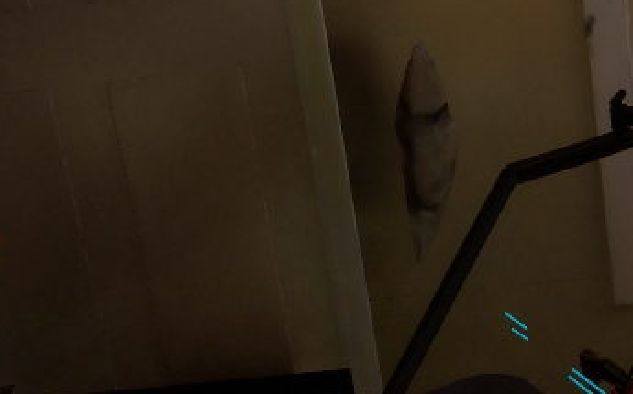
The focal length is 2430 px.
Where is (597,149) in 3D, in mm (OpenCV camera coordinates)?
(404, -69, 3483)

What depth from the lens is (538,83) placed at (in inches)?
166.73

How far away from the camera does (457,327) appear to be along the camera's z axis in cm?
448.0

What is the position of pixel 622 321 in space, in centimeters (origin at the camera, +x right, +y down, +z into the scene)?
(56.4, 23.0, 445.2)

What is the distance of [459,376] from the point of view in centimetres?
453.0

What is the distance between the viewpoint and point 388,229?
4.392 m

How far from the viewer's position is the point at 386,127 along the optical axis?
429.5 cm

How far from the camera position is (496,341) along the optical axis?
14.729ft

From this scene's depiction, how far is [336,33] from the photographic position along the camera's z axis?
13.831 ft

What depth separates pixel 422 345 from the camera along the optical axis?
3.266 metres

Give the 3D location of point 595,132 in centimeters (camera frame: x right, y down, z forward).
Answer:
(49.1, -11.4, 426.9)

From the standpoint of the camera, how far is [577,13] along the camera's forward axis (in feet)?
13.674
